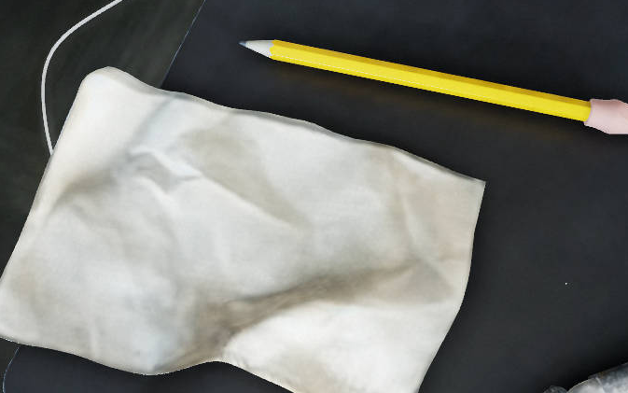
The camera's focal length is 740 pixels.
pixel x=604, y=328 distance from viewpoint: 28 centimeters
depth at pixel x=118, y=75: 29 centimeters
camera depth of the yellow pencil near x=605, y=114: 29 centimeters
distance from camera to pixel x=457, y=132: 30 centimeters
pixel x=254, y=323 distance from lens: 26 centimeters
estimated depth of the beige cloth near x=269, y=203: 28 centimeters
